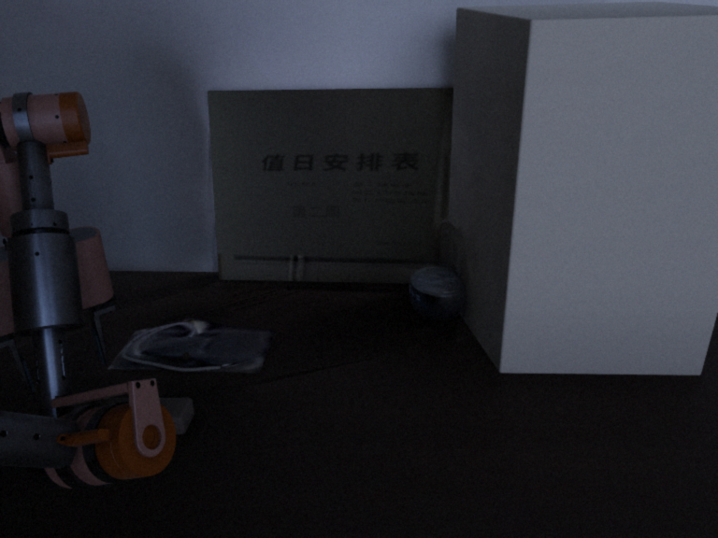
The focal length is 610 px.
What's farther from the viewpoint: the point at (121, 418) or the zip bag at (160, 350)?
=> the zip bag at (160, 350)
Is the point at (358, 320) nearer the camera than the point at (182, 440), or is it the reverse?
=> the point at (182, 440)
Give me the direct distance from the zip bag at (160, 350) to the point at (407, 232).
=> approximately 41.5 cm
